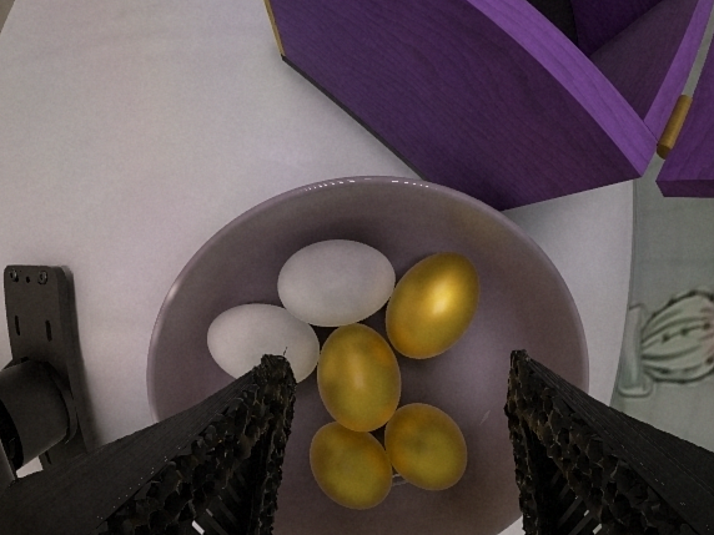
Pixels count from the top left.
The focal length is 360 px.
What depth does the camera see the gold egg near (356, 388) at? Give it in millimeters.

roughly 167 millimeters

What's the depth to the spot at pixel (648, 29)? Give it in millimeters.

roughly 104 millimeters

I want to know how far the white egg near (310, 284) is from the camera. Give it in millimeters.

roughly 165 millimeters

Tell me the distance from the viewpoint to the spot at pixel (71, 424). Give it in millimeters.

roughly 188 millimeters

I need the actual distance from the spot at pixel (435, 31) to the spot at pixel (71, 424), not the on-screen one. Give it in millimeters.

roughly 306 millimeters

